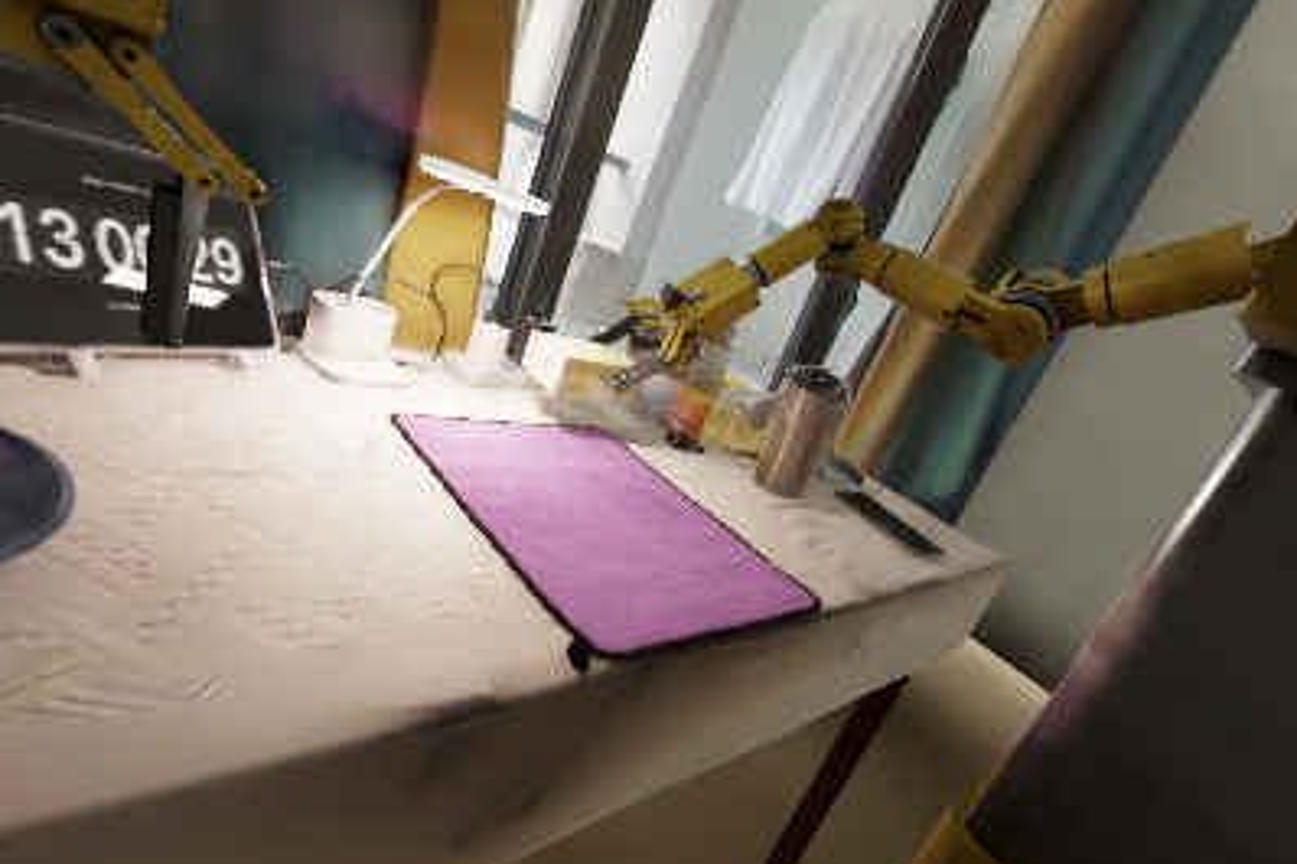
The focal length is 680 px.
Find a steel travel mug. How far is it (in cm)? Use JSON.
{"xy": [790, 422], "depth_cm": 87.9}
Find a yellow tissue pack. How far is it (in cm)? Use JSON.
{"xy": [565, 353], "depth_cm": 80.4}
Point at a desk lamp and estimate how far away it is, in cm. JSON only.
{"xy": [343, 327], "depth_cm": 74.8}
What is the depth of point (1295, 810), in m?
0.301
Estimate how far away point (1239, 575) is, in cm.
31.7
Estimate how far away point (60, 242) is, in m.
0.540
